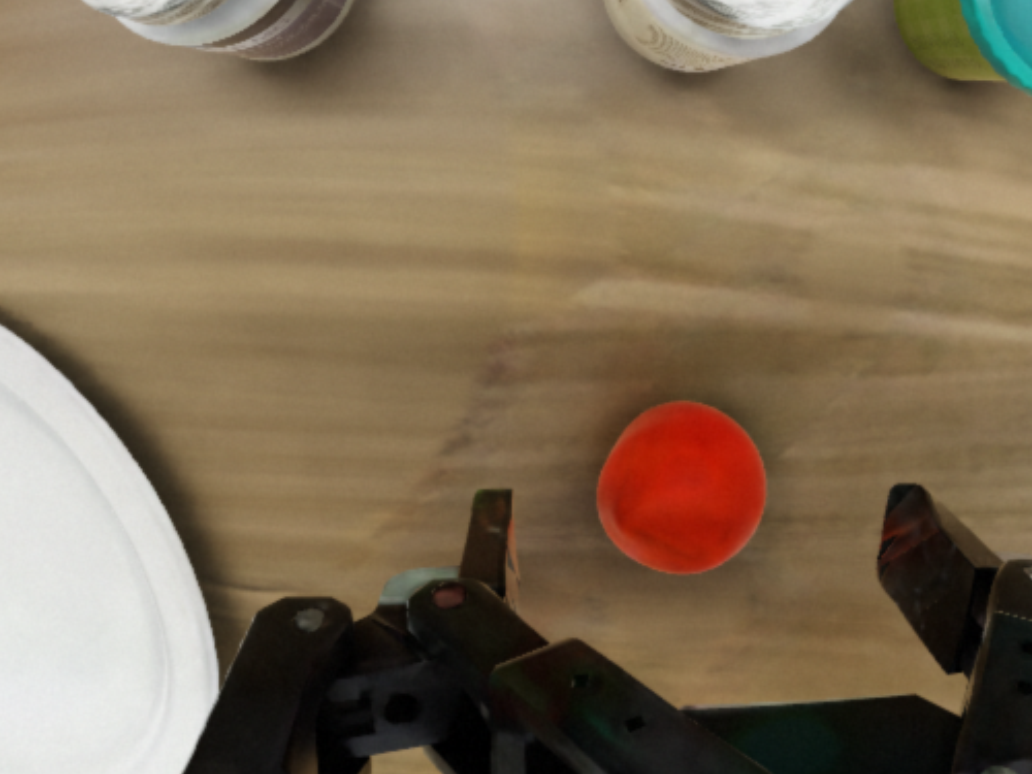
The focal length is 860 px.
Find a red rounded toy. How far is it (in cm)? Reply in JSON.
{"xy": [661, 502], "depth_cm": 20.1}
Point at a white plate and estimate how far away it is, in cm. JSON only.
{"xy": [65, 607], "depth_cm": 25.3}
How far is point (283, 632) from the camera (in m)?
0.103
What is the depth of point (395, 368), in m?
0.231
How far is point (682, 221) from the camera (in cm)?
22.0
